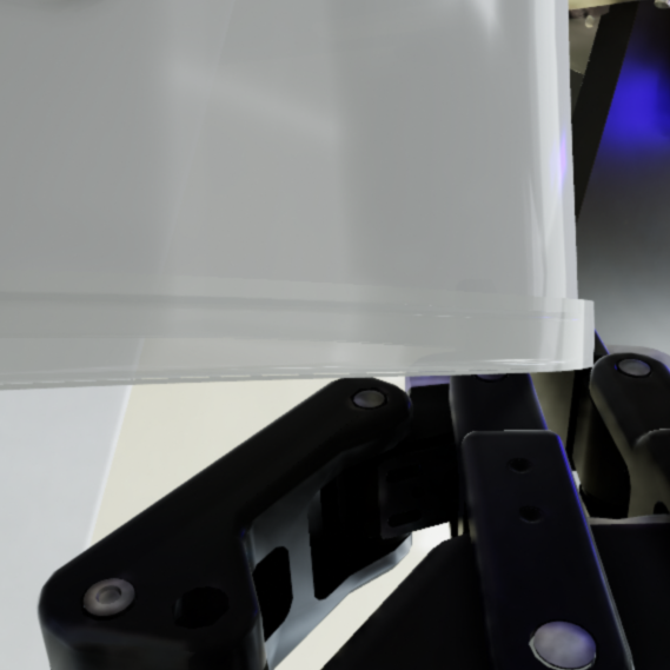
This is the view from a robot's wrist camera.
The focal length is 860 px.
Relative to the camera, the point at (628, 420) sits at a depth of 114 millimeters.
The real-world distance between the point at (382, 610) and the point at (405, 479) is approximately 34 millimeters.
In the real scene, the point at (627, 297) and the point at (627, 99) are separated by 91 millimeters, point to point.
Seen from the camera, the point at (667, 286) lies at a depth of 426 millimeters.
